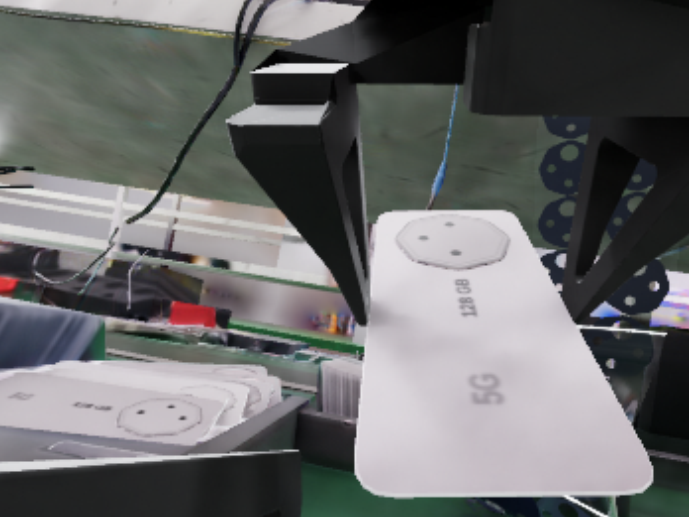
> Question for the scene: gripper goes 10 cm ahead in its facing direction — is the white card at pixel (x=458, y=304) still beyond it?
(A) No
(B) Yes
(A) No
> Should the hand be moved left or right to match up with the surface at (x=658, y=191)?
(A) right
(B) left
(A) right
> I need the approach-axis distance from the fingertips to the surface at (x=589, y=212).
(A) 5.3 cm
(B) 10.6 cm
(A) 5.3 cm
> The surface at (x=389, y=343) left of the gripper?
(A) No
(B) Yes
(B) Yes
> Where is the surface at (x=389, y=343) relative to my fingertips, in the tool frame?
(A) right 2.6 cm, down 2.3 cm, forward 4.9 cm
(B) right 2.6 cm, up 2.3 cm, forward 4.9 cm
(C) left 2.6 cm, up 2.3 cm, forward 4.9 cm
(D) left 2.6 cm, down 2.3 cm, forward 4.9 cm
(C) left 2.6 cm, up 2.3 cm, forward 4.9 cm
